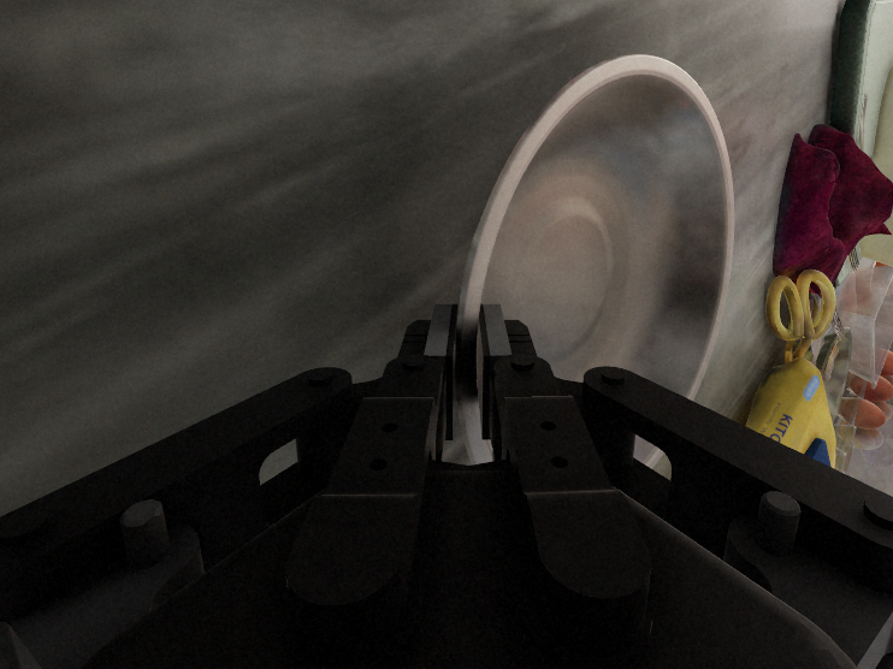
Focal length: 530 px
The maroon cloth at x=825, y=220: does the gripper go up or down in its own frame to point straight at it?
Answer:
down
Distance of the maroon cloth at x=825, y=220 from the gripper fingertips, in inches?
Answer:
about 17.1 in
